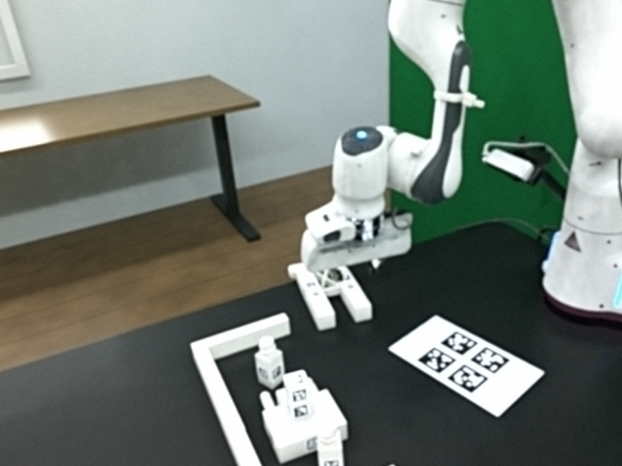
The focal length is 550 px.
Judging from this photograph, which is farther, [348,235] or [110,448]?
[348,235]

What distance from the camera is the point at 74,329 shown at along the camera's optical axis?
2.297 meters

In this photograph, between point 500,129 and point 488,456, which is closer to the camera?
point 488,456

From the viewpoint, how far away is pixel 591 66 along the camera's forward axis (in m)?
0.774

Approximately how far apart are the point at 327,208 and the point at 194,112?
5.374 feet

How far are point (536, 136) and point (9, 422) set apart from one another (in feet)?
4.998

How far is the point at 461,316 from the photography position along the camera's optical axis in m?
1.005

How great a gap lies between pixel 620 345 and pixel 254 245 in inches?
82.04

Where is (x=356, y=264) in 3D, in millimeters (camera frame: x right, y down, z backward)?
(98, 68, -1193)

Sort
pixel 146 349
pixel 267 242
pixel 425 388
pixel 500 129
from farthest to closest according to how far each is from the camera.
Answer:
pixel 267 242, pixel 500 129, pixel 146 349, pixel 425 388

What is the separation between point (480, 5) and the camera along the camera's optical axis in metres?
1.714

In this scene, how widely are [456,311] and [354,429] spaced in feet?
1.107

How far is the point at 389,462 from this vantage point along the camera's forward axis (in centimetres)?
73.9

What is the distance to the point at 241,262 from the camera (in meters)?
2.686

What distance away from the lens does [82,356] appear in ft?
3.225

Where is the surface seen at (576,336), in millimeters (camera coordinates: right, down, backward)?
(454, 177, -934)

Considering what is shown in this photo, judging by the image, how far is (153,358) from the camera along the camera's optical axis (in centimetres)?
96.4
